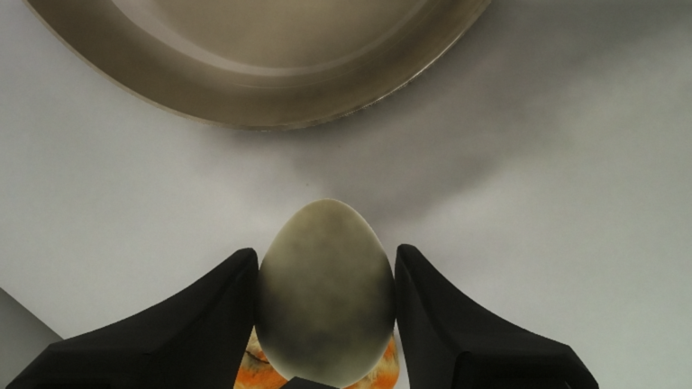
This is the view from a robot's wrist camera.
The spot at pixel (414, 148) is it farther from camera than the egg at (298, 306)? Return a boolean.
true
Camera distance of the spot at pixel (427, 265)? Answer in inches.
approximately 4 in
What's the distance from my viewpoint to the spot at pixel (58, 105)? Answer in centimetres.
approximately 20 cm
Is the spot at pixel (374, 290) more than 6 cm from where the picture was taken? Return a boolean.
true
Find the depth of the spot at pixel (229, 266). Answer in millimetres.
approximately 107 mm
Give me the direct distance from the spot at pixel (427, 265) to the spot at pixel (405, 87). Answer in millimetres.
approximately 90 mm
